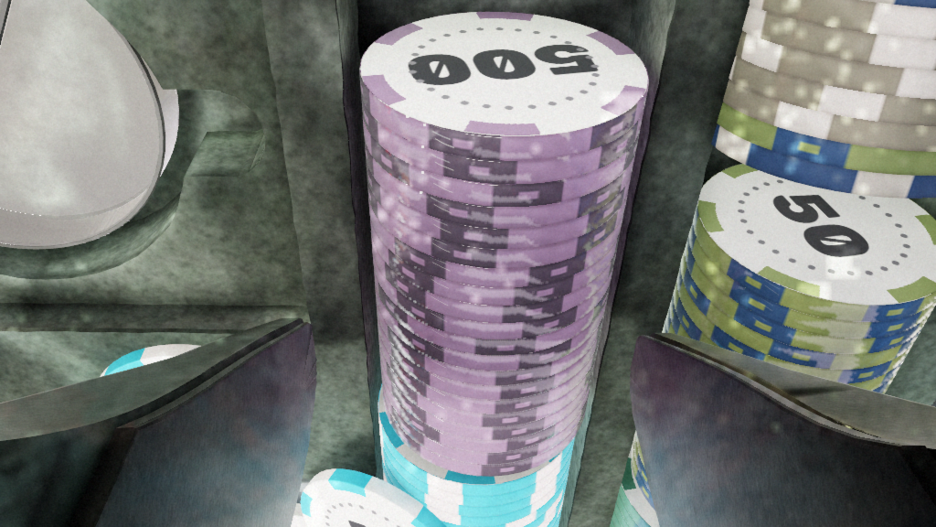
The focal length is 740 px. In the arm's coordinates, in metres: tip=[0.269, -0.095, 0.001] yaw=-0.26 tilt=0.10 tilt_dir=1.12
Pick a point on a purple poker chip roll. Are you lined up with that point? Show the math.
Purple poker chip roll: at (508, 84)
Spot straight below the gripper: (477, 205)
Error right in the picture ≈ 0.003 m
Error up in the picture ≈ 0.036 m
Picture right, in the arm's axes = (cos(yaw), sin(yaw)) = (cos(-0.26), sin(-0.26)) = (0.966, -0.257)
Picture up, in the arm's axes = (-sin(yaw), cos(yaw)) = (0.257, 0.966)
Move = error right × picture right + error up × picture up = 0.003 × (0.966, -0.257) + 0.036 × (0.257, 0.966) = (0.012, 0.034) m
Goal = tip + move = (0.269, -0.095) + (0.012, 0.034) = (0.281, -0.061) m
Length of the move = √(0.012² + 0.034²) = 0.036 m
Lined up (within 0.02 m)? 0.036 ≥ 0.02, so no
